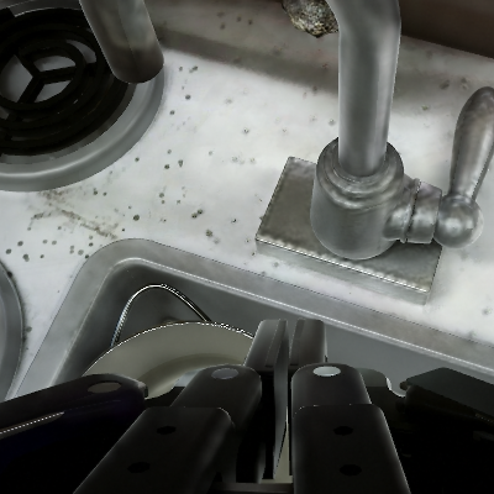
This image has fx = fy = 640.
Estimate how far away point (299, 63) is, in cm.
37.8
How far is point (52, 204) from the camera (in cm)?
34.3
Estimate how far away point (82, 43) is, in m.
0.377
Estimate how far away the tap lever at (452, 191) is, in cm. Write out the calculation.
True size ~ 7.3 cm
Edge pixels: (442, 245), (472, 94)
Apparent size = sqrt((472 - 442)**2 + (245 - 94)**2) = 154 px
Distance = focal length * true size / apparent size = 640 * 7.3 / 154 = 30.3 cm
